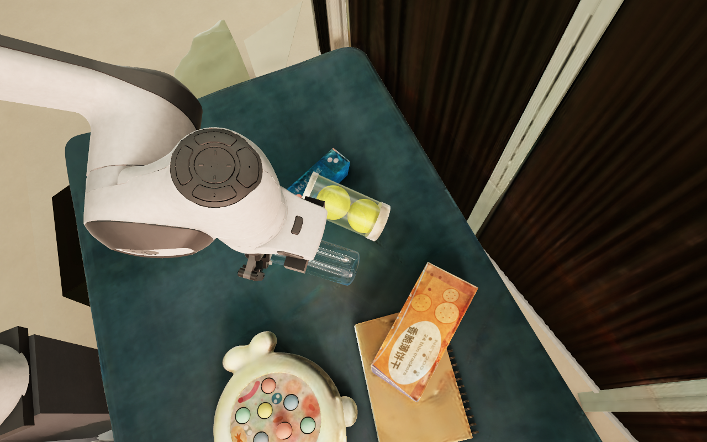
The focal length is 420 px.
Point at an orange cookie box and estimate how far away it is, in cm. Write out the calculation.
Position in the image: (428, 336)
Opposite edges: (393, 386), (452, 274)
Size in the image = √((452 − 393)² + (386 − 274)²) = 127 px
True size ≈ 20.4 cm
Distance = focal length × true size / size in the image = 420 × 20.4 / 127 = 67.5 cm
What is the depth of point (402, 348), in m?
0.66
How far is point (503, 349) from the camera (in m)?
0.70
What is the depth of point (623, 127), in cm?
70.3
